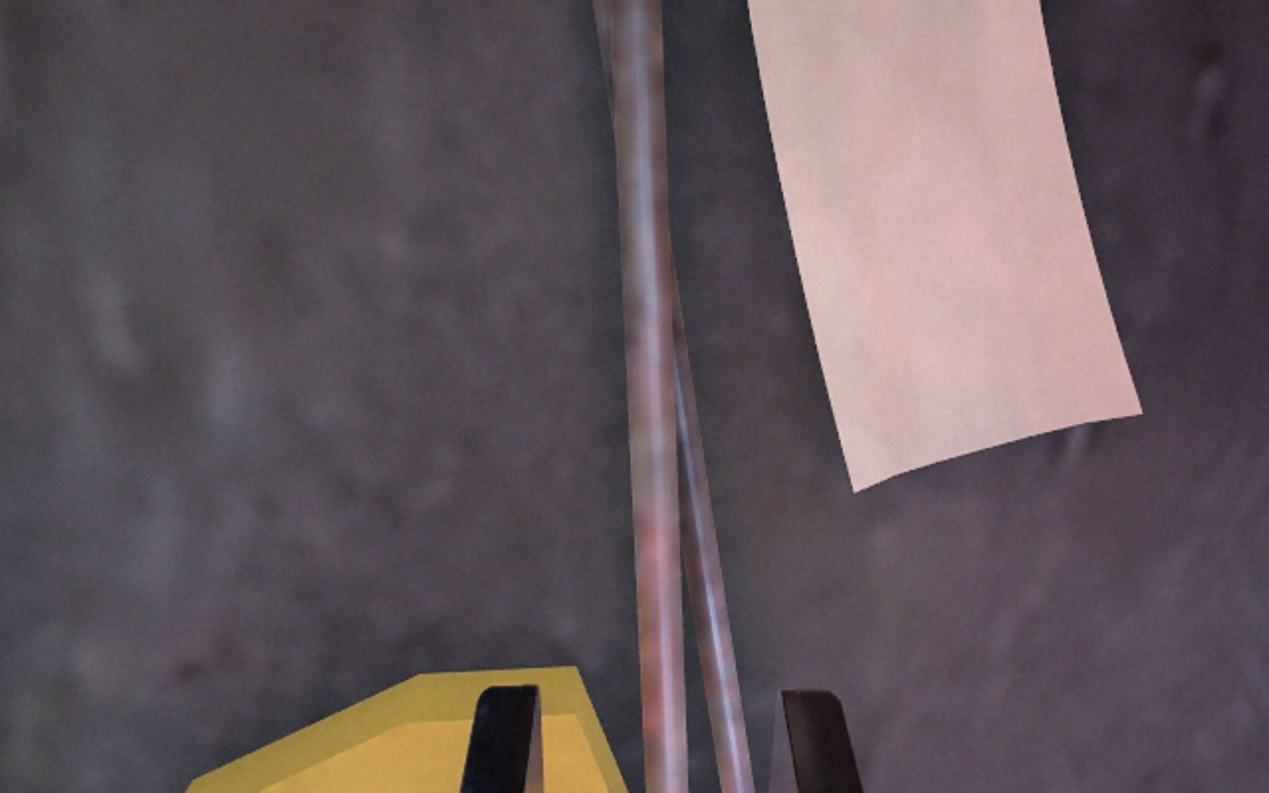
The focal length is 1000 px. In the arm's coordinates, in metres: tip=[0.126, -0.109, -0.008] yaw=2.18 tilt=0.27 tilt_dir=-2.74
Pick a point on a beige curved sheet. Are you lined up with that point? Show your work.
Beige curved sheet: pixel (934, 119)
Going straight down, the gripper lands at: (640, 621)
Gap right in the image ≈ 0.044 m
Gap up in the image ≈ 0.074 m
Image right, in the arm's axes = (cos(yaw), sin(yaw)) = (cos(2.18), sin(2.18)) = (-0.572, 0.820)
Image up, in the arm's axes = (-sin(yaw), cos(yaw)) = (-0.820, -0.572)
Move = gap right * image right + gap up * image up = 0.044 * (-0.572, 0.820) + 0.074 * (-0.820, -0.572) = (-0.086, -0.006) m
Target = tip + move = (0.126, -0.109) + (-0.086, -0.006) = (0.040, -0.115) m
Distance to move = sqrt((-0.086)^2 + (-0.006)^2) = 0.086 m
Lined up (within 0.02 m)? 0.086 >= 0.02, so no
